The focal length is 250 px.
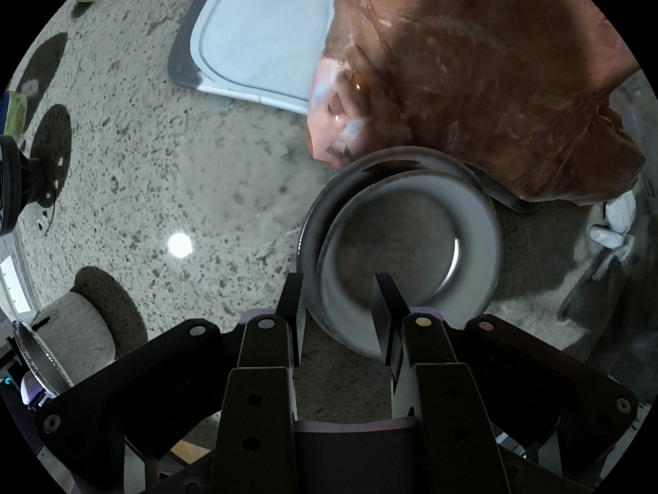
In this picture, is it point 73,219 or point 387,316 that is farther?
point 73,219

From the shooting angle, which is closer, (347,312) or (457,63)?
(457,63)

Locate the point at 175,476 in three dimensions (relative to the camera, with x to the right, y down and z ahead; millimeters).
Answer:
(-25, 37, 22)

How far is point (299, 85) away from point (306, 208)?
0.075m

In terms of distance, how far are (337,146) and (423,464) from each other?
0.437 ft

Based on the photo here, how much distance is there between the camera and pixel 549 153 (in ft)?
0.324

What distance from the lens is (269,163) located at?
143 mm

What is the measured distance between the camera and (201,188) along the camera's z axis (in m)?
0.144

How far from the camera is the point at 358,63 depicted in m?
0.099

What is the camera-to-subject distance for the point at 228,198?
14.7 centimetres

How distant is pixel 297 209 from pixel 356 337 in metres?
0.086

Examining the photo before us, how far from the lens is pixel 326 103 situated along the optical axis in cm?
11.4

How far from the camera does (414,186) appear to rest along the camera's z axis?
147mm

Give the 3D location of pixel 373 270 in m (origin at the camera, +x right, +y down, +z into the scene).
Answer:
(0.029, 0.016, 0.163)

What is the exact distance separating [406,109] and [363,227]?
3.00 inches

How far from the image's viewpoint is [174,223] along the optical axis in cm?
14.8
